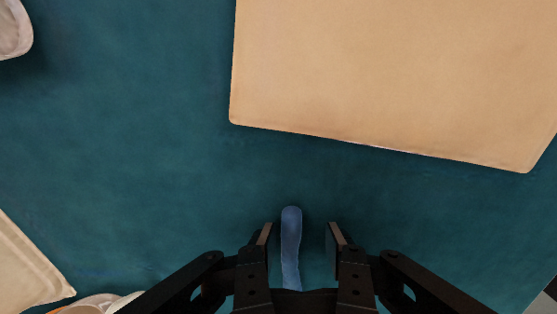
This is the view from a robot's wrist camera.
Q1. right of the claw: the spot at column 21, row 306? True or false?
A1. false

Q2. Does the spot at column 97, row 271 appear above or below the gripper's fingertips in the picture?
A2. below

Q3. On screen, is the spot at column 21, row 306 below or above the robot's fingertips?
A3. below

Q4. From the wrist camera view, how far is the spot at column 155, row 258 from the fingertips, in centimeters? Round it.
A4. 13

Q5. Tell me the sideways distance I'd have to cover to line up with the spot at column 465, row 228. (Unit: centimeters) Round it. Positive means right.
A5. +14

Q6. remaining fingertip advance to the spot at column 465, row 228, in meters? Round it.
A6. 0.02

